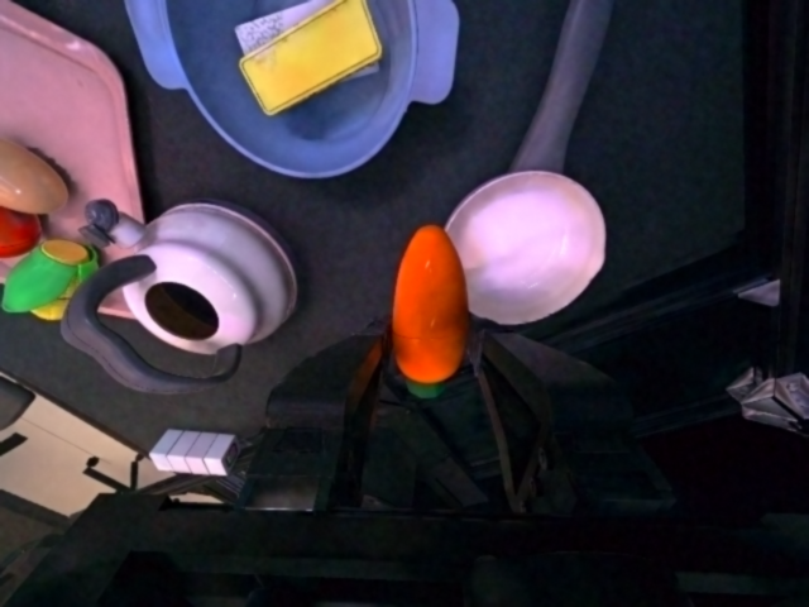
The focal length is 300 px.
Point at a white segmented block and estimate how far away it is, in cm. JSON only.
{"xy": [176, 459], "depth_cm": 37.4}
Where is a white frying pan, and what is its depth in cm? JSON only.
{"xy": [512, 230], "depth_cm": 23.8}
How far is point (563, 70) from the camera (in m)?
0.16
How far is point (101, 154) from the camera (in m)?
0.22
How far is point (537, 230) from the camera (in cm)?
23.7
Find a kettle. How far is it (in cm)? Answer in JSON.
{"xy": [175, 278], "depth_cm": 19.9}
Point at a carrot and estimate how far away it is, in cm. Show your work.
Location: (436, 358)
Endpoints: (393, 309), (468, 313)
Apparent size = √((468 - 393)² + (313 - 309)²) = 75 px
True size ≈ 3.2 cm
Depth = focal length · true size / apparent size = 300 · 3.2 / 75 = 12.8 cm
